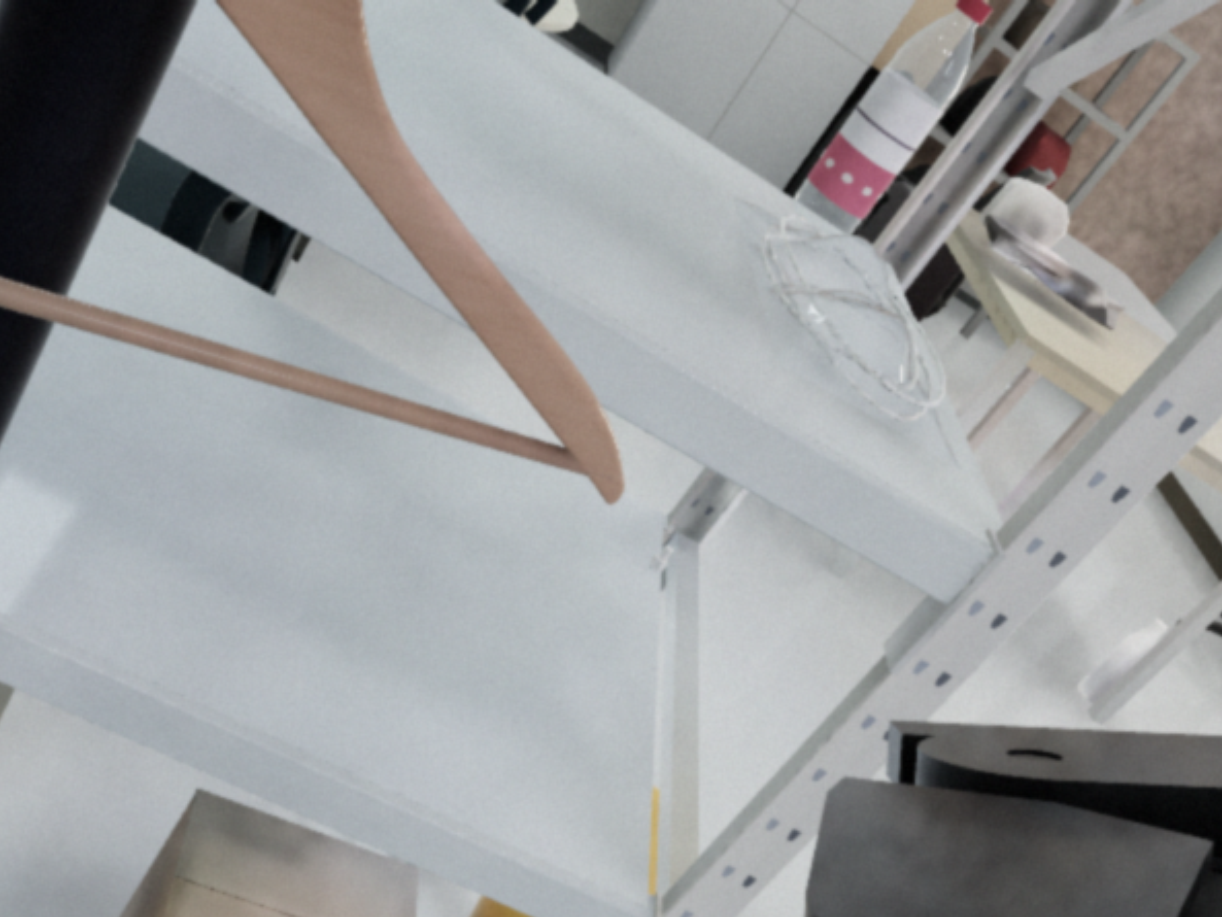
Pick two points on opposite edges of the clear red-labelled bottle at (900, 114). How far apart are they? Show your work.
Real size ≈ 6.9 cm
Endpoints: (867, 91), (927, 133)
Size in the image = √((927 - 867)² + (133 - 91)²) = 73 px
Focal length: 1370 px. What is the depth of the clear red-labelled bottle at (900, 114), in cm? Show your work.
Distance = focal length · real size / size in the image = 1370 · 6.9 / 73 = 129.5 cm
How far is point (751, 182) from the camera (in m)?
1.35
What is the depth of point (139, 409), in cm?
122.3
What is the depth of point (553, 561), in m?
1.42
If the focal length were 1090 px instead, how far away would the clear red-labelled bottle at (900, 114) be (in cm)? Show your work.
Distance = focal length · real size / size in the image = 1090 · 6.9 / 73 = 103.0 cm
